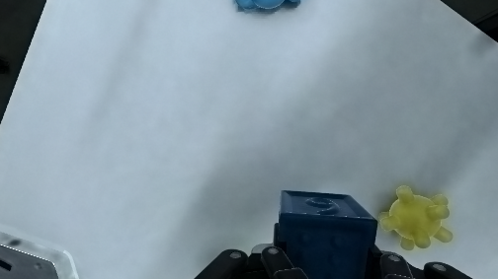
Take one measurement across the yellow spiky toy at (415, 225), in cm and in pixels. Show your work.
Real size ~ 6.1 cm
Endpoints: (410, 188), (419, 248)
Size in the image = sqrt((419 - 410)**2 + (248 - 188)**2) = 61 px
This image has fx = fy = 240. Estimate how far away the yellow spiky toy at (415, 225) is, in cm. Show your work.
Distance = focal length * real size / size in the image = 240 * 6.1 / 61 = 24.0 cm
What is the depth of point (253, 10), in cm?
25.9
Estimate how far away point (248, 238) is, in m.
0.312
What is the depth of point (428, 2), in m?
0.251
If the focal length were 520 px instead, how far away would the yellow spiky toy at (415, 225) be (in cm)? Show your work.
Distance = focal length * real size / size in the image = 520 * 6.1 / 61 = 52.0 cm
